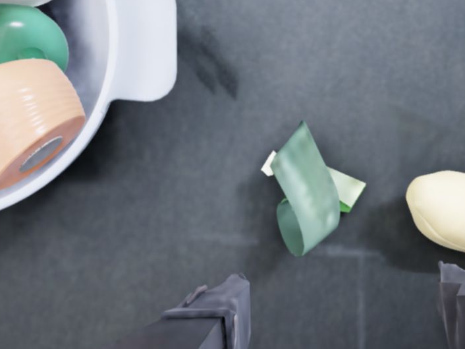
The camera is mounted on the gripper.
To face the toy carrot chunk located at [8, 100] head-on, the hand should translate 9.4 centimeters to the left and 2.7 centimeters up.
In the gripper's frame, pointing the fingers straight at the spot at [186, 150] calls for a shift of 5.5 centimeters to the left and 1.7 centimeters down.
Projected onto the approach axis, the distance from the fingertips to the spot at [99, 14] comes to 10.4 centimeters.
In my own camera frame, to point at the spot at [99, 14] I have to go up.
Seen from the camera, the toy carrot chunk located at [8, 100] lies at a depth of 17.8 centimeters.
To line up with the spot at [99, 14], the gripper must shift left.
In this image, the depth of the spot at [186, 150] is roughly 25.4 centimeters.
